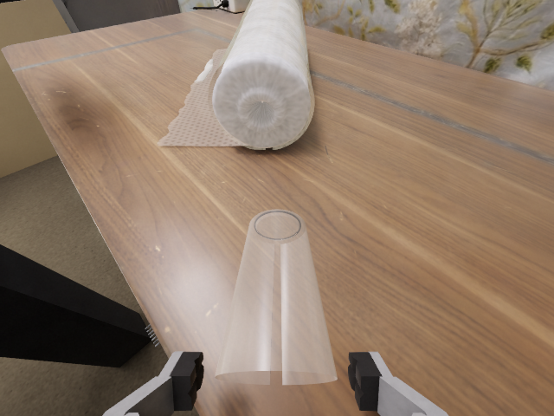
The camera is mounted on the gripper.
<question>Range to point (396, 315) (centimeters)? Digits only.</question>
<answer>18.2</answer>
<question>the depth at the clear plastic cup at (259, 326) (centimeters)? Digits only.</question>
<answer>11.9</answer>
<question>Any idea how far the white bubble wrap roll at (267, 73) is from the clear plastic cup at (259, 326) (centimeters)? Digits only.</question>
<answer>23.6</answer>
<question>distance camera the white bubble wrap roll at (267, 73)
Measure in centimeters. Digits only.</question>
<answer>23.5</answer>
<question>In the actual world, point (212, 174) is how far from point (331, 94) (centimeters)? Digits only.</question>
<answer>28.7</answer>
<question>Need to know if point (212, 174) is further from the camera than point (382, 321).</question>
<answer>yes</answer>
